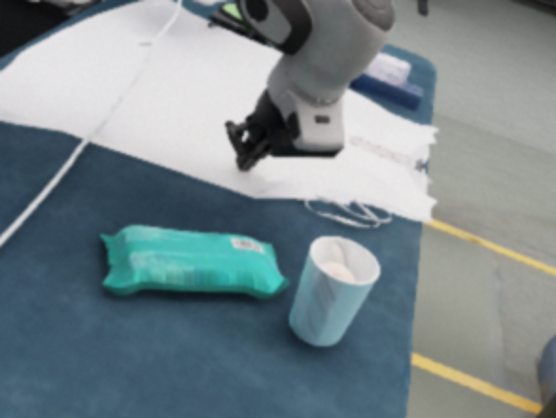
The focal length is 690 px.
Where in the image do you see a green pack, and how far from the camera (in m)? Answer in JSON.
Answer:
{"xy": [142, 267], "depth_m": 0.731}

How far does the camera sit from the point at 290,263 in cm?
86.2

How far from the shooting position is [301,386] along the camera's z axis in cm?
69.6

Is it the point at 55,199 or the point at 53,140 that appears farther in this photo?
the point at 53,140

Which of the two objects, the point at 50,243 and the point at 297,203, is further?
the point at 297,203

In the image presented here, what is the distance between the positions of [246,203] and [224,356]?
29.3 centimetres

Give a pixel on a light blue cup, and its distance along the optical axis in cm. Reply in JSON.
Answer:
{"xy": [311, 314], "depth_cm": 72.7}

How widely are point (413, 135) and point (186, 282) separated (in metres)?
0.697

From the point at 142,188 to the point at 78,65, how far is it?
0.338 metres

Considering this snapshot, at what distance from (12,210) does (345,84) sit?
0.408 metres

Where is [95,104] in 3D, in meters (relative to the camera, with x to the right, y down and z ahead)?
(-0.271, -0.154, 1.041)

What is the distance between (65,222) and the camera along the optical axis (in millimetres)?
802

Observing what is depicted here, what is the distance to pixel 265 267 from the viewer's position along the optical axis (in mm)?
788

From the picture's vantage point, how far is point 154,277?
731mm

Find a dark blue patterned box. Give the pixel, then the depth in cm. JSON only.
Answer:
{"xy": [382, 89], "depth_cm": 139.9}

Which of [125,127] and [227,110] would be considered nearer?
[125,127]

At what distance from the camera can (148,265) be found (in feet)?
2.405

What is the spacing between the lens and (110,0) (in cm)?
140.6

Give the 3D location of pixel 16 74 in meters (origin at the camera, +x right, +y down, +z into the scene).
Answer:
(-0.388, -0.198, 1.045)

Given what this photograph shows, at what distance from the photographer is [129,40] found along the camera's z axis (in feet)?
4.164
